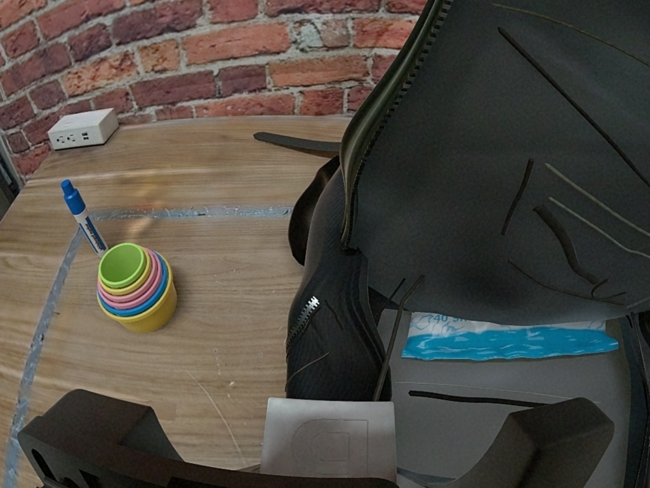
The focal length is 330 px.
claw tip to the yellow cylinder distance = 23.2 cm
